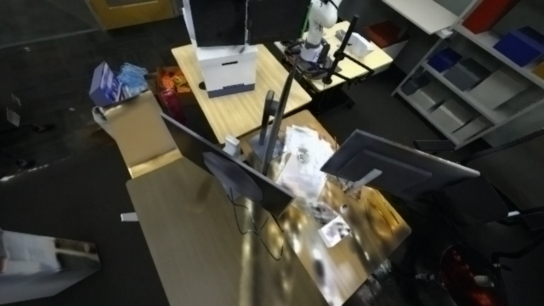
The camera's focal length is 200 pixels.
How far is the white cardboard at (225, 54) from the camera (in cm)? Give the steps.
True size ≈ 35.8 cm
Endpoints: (194, 53), (258, 57)
Size in pixels = √((258 - 194)² + (57 - 53)²) = 64 px
Distance from the camera = focal length × true size / size in pixels = 200 × 35.8 / 64 = 111.9 cm
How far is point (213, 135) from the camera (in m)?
2.158
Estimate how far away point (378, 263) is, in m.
1.056
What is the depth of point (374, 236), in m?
1.120
